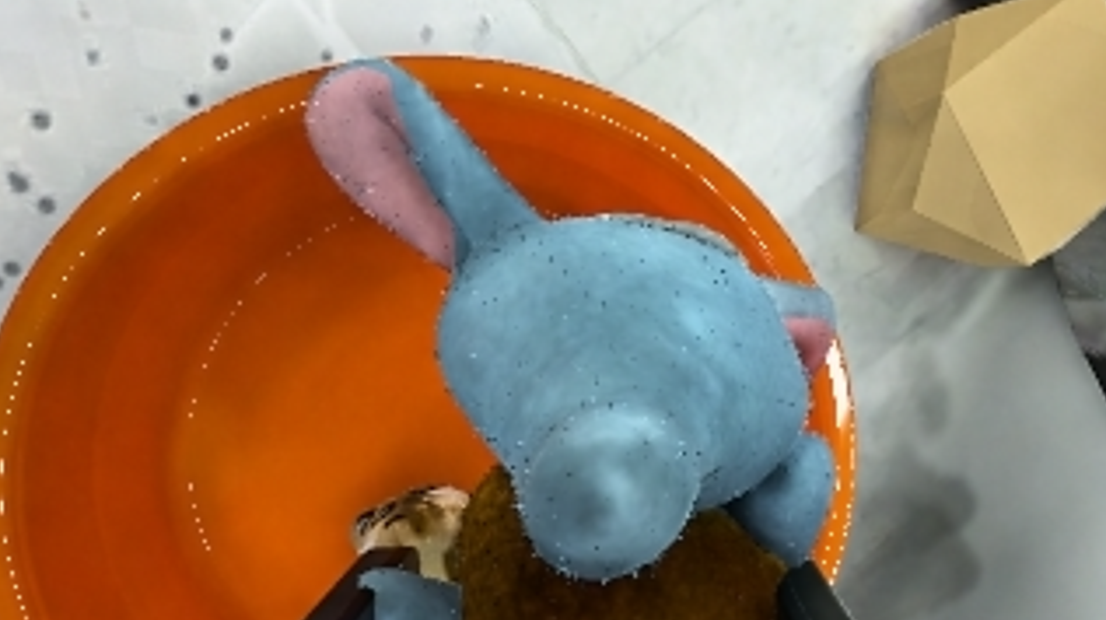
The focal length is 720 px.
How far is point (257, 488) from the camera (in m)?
0.166
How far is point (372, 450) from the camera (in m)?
0.169
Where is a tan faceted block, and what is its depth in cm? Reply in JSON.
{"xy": [1002, 180], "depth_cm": 63.5}
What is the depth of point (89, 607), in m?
0.136
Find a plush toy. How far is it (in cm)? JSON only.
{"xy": [603, 338], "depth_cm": 6.0}
